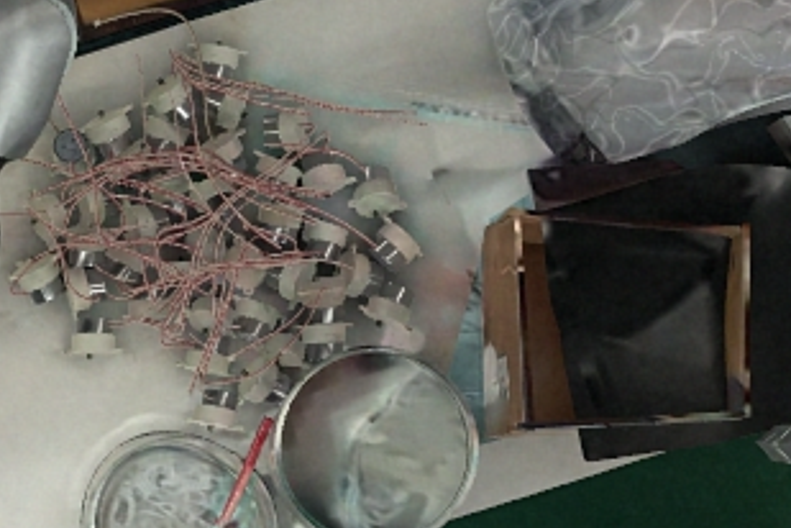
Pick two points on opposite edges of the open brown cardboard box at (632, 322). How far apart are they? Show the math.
Physical size ≈ 18.3 cm
Opposite edges: (481, 322), (749, 322)
Size in the image = 749 − 481 = 268 px
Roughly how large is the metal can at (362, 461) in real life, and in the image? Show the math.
Physical size ≈ 13.6 cm
Opposite edges: (302, 522), (447, 376)
Size in the image = √((447 − 302)² + (522 − 376)²) = 206 px
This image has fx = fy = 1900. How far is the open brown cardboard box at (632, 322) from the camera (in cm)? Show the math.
Distance = focal length × physical size / size in the image = 1900 × 18.3 / 268 = 129.7 cm
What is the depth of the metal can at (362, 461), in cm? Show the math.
Distance = focal length × physical size / size in the image = 1900 × 13.6 / 206 = 125.4 cm
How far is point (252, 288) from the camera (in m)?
1.322
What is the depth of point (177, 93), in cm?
133.2
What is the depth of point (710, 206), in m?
1.251
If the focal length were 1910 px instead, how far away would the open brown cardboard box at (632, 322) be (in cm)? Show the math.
Distance = focal length × physical size / size in the image = 1910 × 18.3 / 268 = 130.4 cm
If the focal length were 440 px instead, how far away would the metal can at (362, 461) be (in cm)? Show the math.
Distance = focal length × physical size / size in the image = 440 × 13.6 / 206 = 29.0 cm
